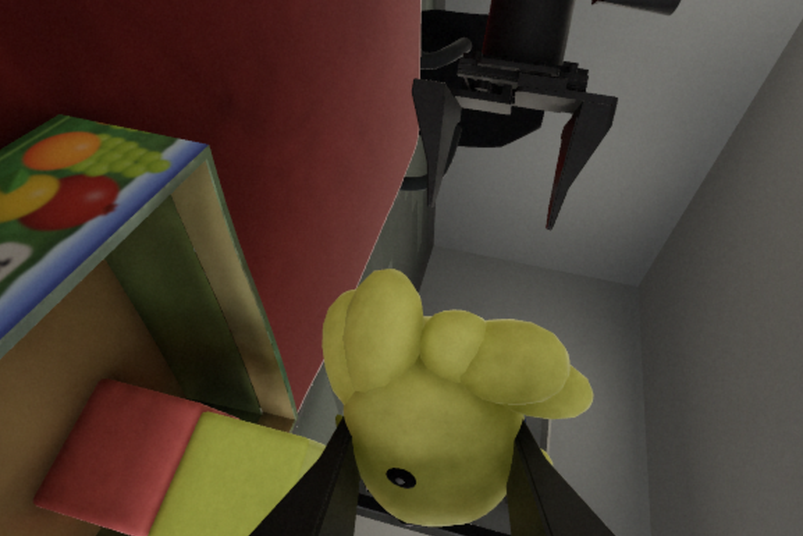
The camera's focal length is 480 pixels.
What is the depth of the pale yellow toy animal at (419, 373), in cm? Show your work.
Physical size: about 6.9 cm
Edges: (338, 297), (512, 461)
Size in pixels = sqrt((512 - 338)^2 + (461 - 297)^2) = 239 px
Depth = focal length * physical size / size in pixels = 480 * 6.9 / 239 = 13.9 cm
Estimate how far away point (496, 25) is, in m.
0.318
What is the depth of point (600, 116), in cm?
28.5
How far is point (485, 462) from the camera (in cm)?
13.0
